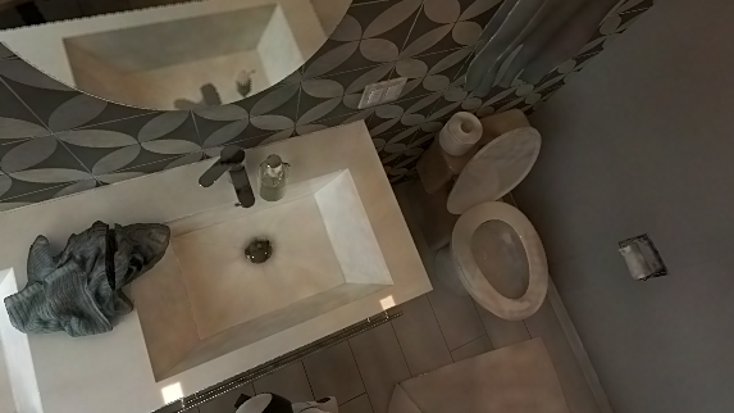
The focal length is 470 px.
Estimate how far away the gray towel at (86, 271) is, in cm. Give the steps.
True size ≈ 21.5 cm
Opposite edges: (84, 335), (88, 228)
Apparent size = √((88 - 84)² + (335 - 228)²) = 107 px
Distance from the camera = focal length × true size / apparent size = 470 × 21.5 / 107 = 94.4 cm
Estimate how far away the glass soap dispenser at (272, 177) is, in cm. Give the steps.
True size ≈ 6.8 cm
Opposite edges: (257, 175), (288, 180)
Apparent size = √((288 - 257)² + (180 - 175)²) = 31 px
Distance from the camera = focal length × true size / apparent size = 470 × 6.8 / 31 = 103.1 cm
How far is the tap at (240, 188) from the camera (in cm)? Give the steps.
True size ≈ 8.8 cm
Opposite edges: (235, 170), (246, 207)
Apparent size = √((246 - 235)² + (207 - 170)²) = 39 px
Distance from the camera = focal length × true size / apparent size = 470 × 8.8 / 39 = 106.1 cm
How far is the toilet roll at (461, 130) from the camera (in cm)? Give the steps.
True size ≈ 15.1 cm
Opposite edges: (443, 149), (476, 117)
Apparent size = √((476 - 443)² + (149 - 117)²) = 46 px
Distance from the camera = focal length × true size / apparent size = 470 × 15.1 / 46 = 154.3 cm
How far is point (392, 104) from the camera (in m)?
1.31
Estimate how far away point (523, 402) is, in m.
2.07
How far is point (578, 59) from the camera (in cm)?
159.0
